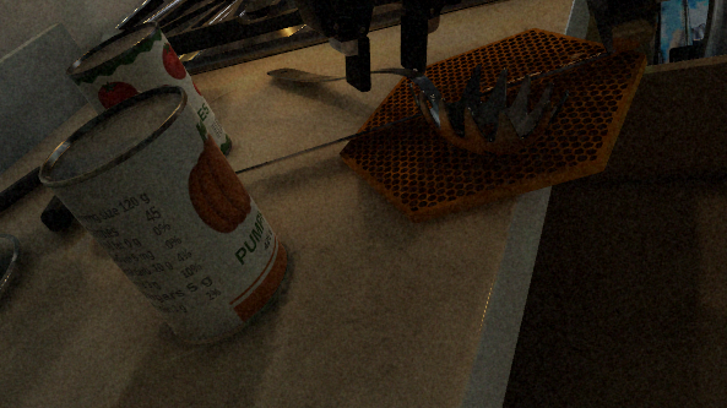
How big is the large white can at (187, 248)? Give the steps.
Physical span ≈ 13.5 cm
Edge pixels: (98, 114), (241, 329)
Span in the image = √((241 - 98)² + (329 - 114)²) = 258 px
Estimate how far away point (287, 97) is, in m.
0.526
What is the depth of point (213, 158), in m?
0.286
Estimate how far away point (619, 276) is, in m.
0.463
